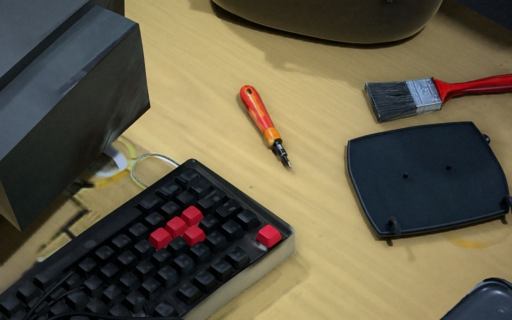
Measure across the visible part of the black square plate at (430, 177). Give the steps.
Real span ≈ 14.7 cm
Endpoints: (355, 191), (500, 164)
Span in the image = √((500 - 355)² + (191 - 164)²) = 147 px
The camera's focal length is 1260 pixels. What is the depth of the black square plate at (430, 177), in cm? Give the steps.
Depth = focal length · real span / span in the image = 1260 · 14.7 / 147 = 126.0 cm
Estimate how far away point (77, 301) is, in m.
1.076
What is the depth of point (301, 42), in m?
1.343
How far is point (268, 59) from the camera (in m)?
1.325
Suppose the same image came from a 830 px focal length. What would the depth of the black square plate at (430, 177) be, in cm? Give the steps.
Depth = focal length · real span / span in the image = 830 · 14.7 / 147 = 83.0 cm
